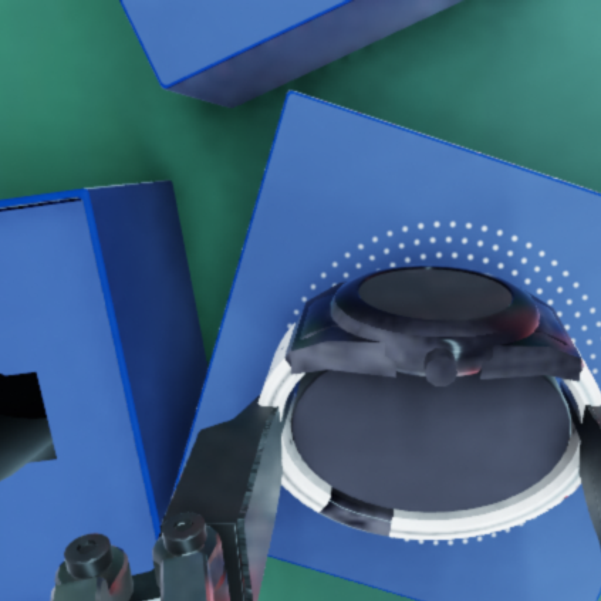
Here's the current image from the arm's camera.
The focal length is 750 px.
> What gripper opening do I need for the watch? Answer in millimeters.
69 millimeters, roughly.
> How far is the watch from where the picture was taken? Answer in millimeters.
The camera is 153 millimeters from the watch.
